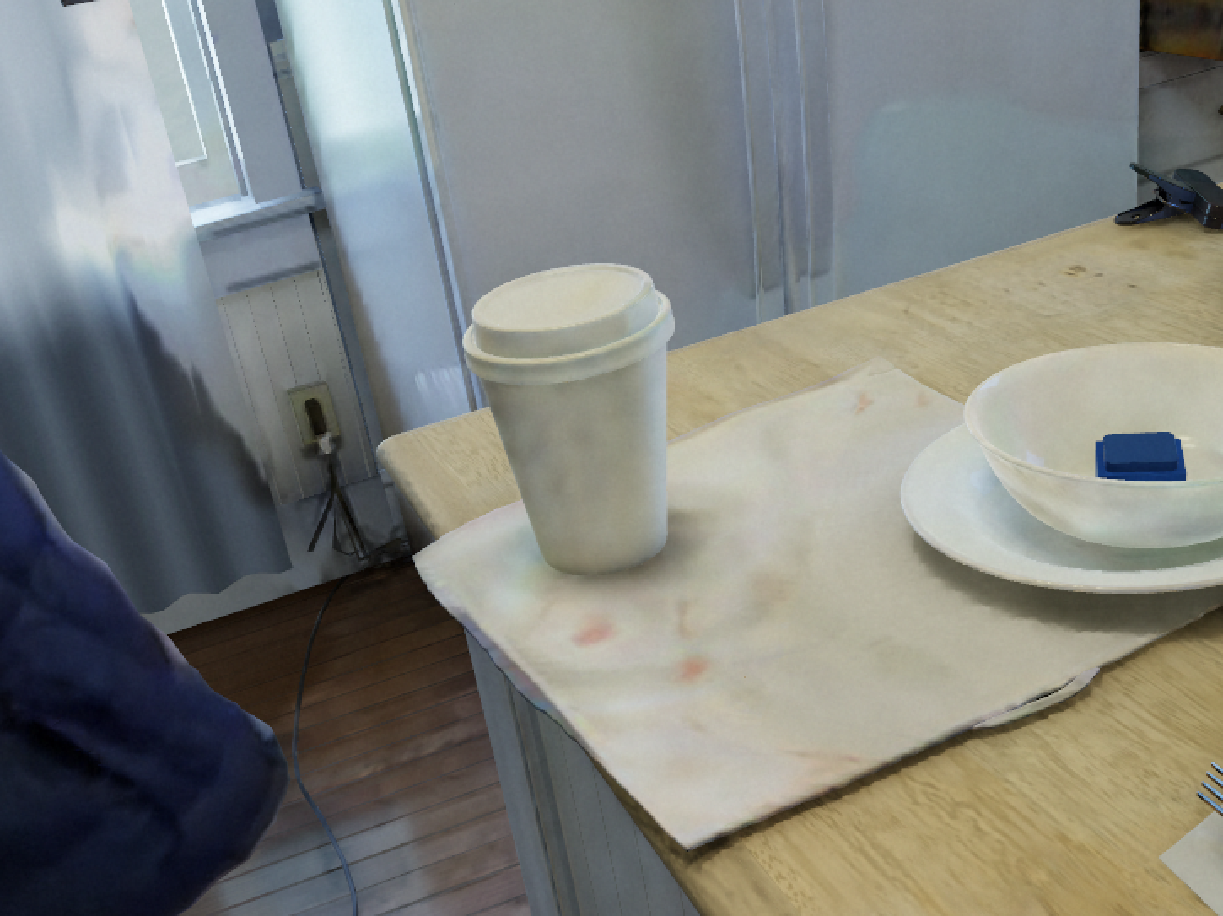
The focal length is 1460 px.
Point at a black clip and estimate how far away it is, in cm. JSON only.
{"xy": [1181, 188], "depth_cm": 88.7}
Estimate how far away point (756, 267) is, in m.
1.767
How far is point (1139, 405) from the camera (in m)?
0.642
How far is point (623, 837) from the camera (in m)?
0.718
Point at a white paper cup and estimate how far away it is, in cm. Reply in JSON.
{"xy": [571, 436], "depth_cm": 60.5}
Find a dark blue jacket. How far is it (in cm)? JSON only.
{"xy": [46, 797], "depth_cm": 65.8}
